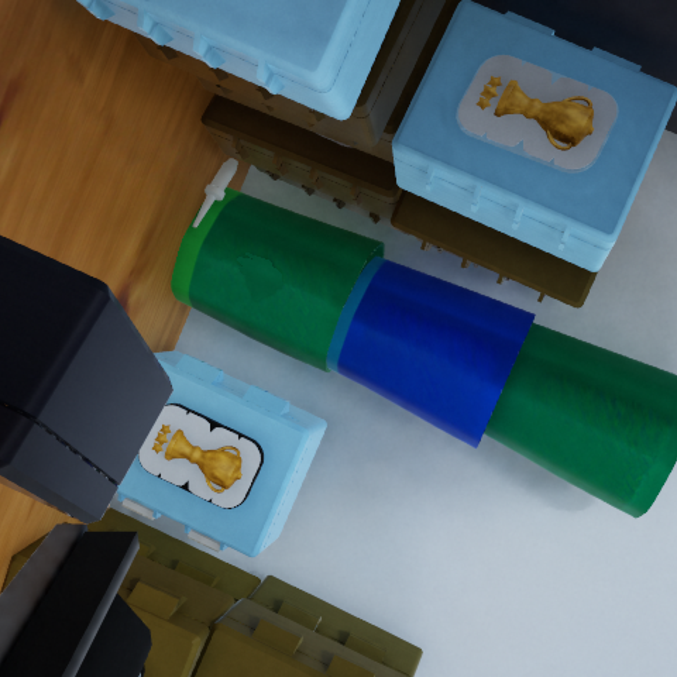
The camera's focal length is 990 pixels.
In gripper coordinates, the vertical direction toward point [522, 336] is down.
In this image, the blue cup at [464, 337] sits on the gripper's right.
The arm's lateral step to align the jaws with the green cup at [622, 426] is 11 cm right.
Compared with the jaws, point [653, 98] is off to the right.
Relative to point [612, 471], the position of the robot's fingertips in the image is lower.
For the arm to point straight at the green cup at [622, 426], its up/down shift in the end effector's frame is 17 cm down.
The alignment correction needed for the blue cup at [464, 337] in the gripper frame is 2 cm right and 13 cm down.
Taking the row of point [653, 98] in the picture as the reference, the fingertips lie below it.
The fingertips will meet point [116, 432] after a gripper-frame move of 9 cm left, 5 cm down and 13 cm forward.
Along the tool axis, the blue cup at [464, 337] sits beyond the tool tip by 42 cm.
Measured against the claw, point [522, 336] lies right.
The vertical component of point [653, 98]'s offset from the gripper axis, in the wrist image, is 2 cm up.
